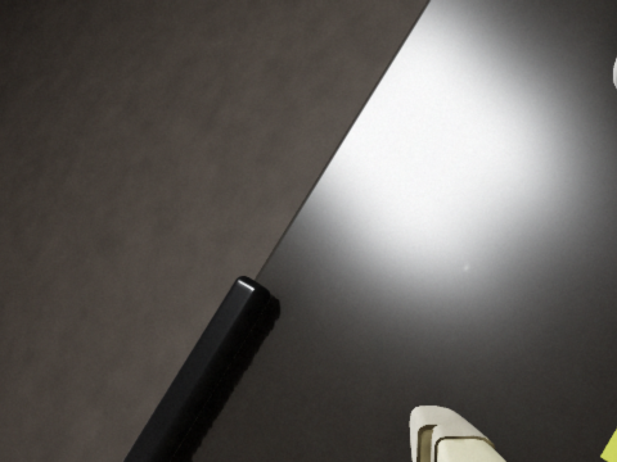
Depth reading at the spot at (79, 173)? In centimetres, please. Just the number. 163
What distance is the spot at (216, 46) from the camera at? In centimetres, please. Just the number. 156
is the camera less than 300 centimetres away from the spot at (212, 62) yes
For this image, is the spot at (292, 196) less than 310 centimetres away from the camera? yes
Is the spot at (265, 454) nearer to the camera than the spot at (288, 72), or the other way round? spot at (265, 454)
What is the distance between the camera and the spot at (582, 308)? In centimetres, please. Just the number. 20
